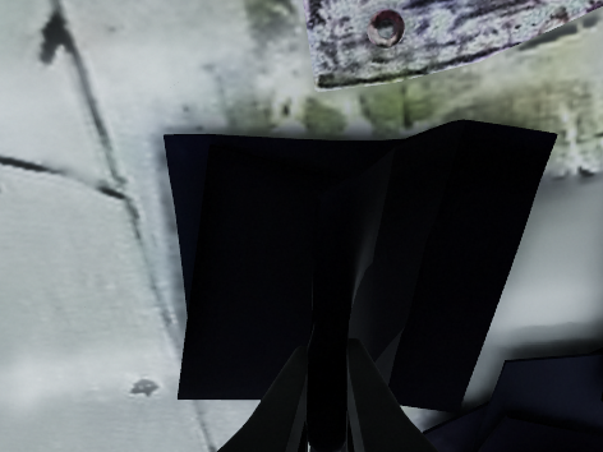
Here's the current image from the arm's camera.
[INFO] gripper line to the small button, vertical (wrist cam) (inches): up 3.0
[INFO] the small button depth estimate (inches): 5.9
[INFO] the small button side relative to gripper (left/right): right
